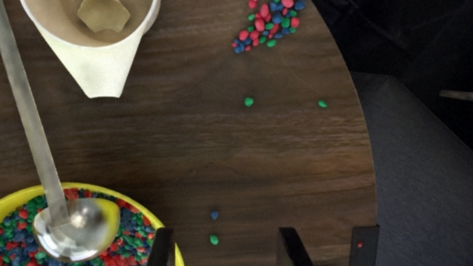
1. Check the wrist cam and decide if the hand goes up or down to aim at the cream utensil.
Should be up.
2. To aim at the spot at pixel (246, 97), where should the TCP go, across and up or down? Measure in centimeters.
Shift it 2.6 cm to the right and 3.0 cm up.
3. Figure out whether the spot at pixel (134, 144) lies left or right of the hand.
Left!
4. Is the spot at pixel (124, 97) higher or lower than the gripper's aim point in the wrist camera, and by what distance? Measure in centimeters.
Shift 3.1 cm up to line up.
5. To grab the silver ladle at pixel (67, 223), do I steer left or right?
Should be left.
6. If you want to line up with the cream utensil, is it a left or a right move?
Left for the cream utensil.
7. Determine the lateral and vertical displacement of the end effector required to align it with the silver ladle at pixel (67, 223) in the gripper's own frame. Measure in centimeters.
Aligning the claw with the silver ladle at pixel (67, 223) in the gripper frame takes 10.4 cm to the left and 4.4 cm down.
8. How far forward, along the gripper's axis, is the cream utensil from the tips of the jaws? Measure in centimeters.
It's 17.7 cm.
